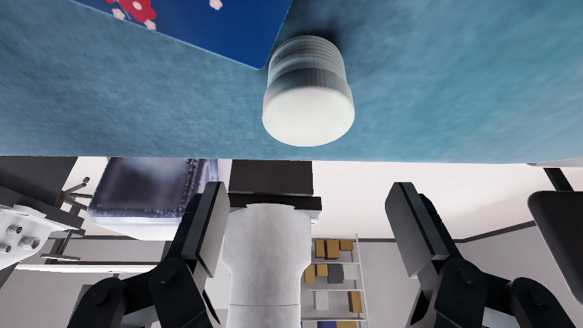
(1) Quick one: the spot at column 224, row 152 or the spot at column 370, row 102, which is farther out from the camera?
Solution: The spot at column 224, row 152.
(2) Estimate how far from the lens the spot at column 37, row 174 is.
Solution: Approx. 0.420 m.
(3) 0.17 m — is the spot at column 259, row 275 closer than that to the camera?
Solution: No.
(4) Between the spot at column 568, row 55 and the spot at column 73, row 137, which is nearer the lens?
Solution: The spot at column 568, row 55.
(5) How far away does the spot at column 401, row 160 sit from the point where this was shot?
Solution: Approx. 0.274 m.
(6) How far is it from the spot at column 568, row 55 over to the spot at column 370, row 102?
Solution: Approx. 0.125 m.
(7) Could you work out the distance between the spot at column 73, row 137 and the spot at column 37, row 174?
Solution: Approx. 0.312 m.
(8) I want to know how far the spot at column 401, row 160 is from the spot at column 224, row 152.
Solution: Approx. 0.209 m.
